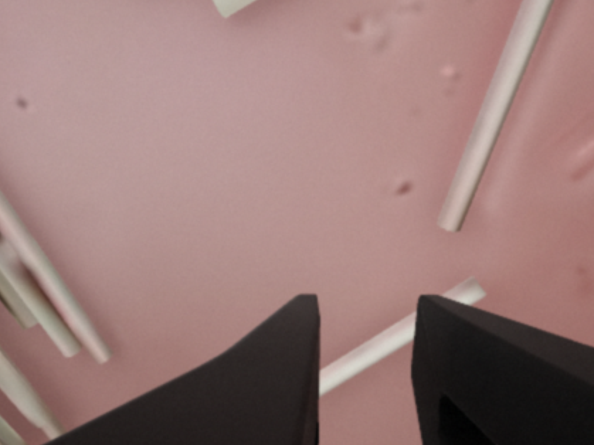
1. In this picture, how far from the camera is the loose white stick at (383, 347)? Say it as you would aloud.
One hundred twenty-five millimetres.
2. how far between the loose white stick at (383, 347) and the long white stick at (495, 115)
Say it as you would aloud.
Sixty-one millimetres.
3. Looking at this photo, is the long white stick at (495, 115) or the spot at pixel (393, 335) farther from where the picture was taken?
The spot at pixel (393, 335).
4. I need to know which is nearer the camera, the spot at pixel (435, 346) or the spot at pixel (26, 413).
The spot at pixel (435, 346).
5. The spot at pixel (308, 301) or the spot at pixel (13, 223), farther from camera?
The spot at pixel (13, 223).
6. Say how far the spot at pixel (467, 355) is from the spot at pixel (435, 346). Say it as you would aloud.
Eleven millimetres.
